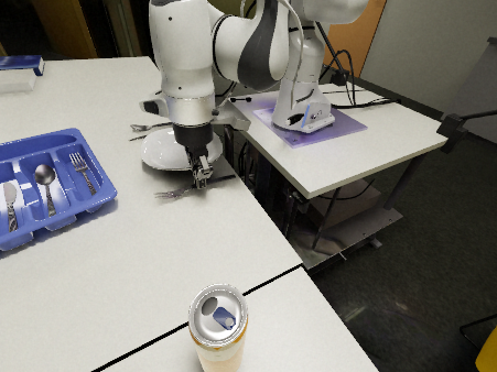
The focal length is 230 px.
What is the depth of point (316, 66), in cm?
63.4
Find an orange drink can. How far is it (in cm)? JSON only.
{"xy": [215, 325], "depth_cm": 21.3}
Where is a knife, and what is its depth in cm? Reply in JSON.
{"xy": [11, 200], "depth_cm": 48.8}
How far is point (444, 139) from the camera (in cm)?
81.7
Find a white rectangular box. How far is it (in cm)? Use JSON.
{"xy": [25, 80], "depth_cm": 88.8}
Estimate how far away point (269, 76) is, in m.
0.364
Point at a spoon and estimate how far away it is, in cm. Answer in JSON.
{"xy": [44, 171], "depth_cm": 55.6}
